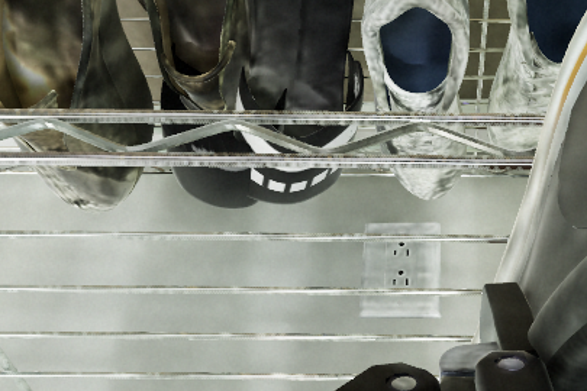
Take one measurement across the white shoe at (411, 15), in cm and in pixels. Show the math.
True size ≈ 8.2 cm
Edges: (362, 15), (469, 15)
Apparent size = 469 − 362 = 107 px
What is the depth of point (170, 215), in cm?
83.0
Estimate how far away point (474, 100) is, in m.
0.914
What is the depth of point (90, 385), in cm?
69.6
